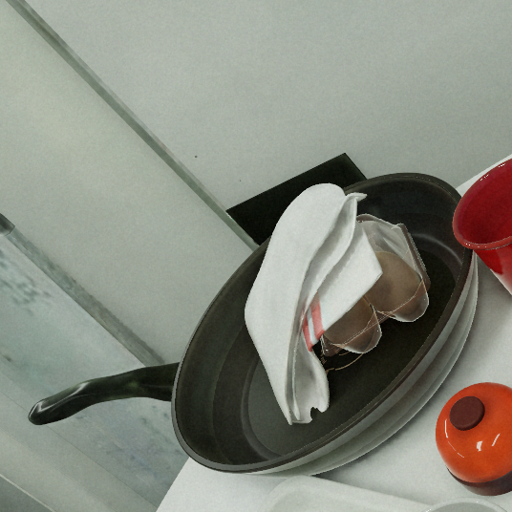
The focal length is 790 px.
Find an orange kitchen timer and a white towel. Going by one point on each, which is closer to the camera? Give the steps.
Orange kitchen timer: at (478, 436), depth ≈ 48.1 cm
White towel: at (299, 282), depth ≈ 62.3 cm
Compare the depths: 48.1 < 62.3
Closer to the camera: orange kitchen timer
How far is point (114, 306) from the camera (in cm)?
130.3
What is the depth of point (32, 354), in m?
1.433
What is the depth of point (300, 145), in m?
0.967
